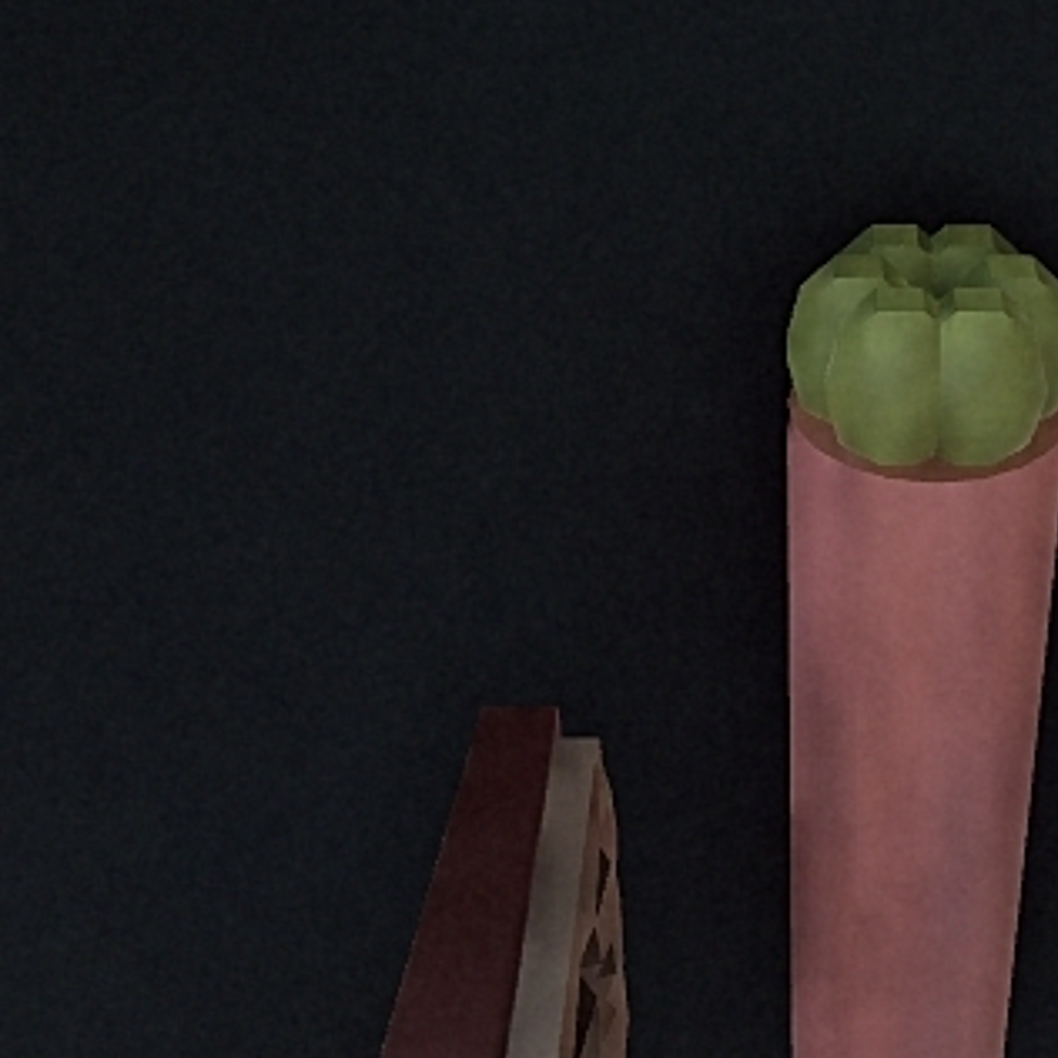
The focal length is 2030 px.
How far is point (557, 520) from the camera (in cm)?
10.7
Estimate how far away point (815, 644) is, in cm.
9.8
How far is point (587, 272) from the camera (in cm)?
9.8
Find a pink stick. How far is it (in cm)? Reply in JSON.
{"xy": [898, 534], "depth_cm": 9.1}
